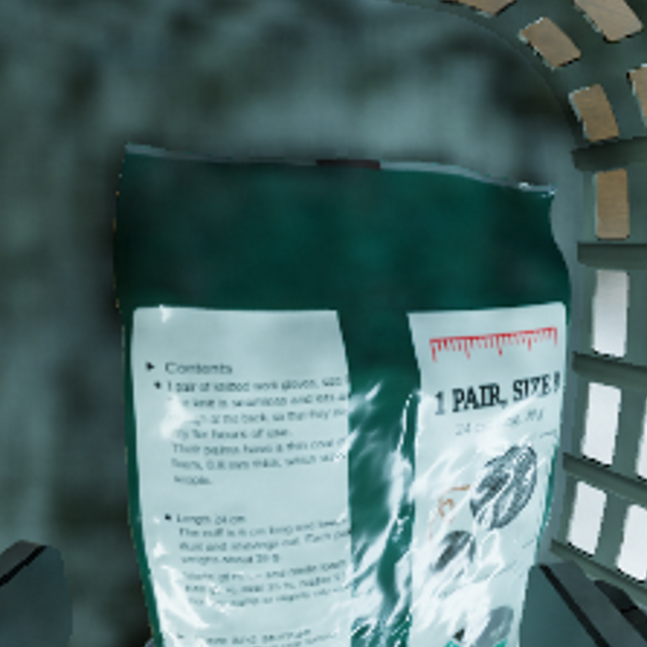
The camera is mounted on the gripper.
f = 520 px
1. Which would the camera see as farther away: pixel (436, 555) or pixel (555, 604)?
Pixel (436, 555).
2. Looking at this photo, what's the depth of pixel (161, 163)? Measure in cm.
11.7 cm.
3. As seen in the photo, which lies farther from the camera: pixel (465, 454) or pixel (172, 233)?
Pixel (465, 454).
